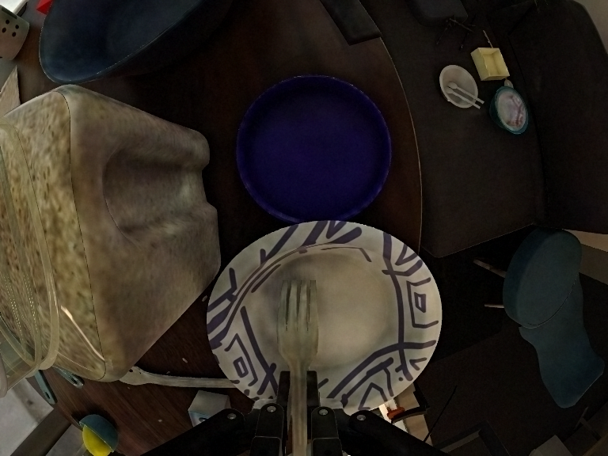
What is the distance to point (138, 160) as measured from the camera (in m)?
0.096

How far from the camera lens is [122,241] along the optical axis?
0.220ft

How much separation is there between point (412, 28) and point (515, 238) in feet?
4.333

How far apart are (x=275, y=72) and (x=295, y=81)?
22 mm

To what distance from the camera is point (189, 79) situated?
15.4 centimetres

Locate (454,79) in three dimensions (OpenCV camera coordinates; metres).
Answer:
(0.558, -0.552, 0.756)

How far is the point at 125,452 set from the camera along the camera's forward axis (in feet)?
0.788

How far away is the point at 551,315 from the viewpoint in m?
0.852

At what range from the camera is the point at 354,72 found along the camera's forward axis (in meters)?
0.151

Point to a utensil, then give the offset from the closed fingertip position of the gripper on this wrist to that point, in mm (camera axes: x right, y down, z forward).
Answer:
(301,344), offset (2, -32, -6)

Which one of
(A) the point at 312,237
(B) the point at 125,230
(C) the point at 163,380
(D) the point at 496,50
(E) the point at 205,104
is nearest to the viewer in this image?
(B) the point at 125,230

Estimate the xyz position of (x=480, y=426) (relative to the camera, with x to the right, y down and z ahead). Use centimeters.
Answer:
(50.9, 57.3, 48.0)

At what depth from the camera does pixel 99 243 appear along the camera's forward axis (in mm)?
56

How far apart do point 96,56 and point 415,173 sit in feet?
0.865

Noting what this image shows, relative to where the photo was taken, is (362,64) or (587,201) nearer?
(362,64)

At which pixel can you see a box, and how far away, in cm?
(492,65), 73.4 cm

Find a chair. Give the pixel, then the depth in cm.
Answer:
(551, 271), 80.8 cm

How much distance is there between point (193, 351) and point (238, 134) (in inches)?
6.85

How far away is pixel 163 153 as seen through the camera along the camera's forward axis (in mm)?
108

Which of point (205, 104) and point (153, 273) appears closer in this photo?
point (153, 273)
